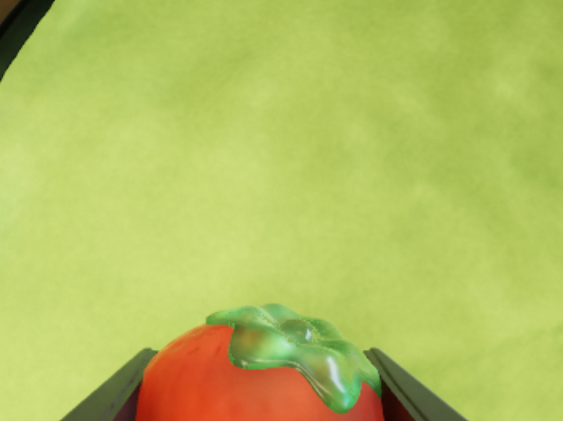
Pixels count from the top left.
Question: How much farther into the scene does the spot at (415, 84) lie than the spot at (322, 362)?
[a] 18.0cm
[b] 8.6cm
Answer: [b] 8.6cm

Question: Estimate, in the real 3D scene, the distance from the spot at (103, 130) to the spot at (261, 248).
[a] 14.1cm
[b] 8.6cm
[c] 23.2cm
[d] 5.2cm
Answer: [d] 5.2cm

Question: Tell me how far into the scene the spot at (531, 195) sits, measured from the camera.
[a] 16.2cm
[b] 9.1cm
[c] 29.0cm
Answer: [a] 16.2cm

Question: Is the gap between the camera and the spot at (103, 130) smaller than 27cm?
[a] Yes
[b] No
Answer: [a] Yes

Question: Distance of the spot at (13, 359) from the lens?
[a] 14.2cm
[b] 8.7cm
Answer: [a] 14.2cm

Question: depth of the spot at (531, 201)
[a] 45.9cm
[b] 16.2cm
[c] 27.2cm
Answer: [b] 16.2cm

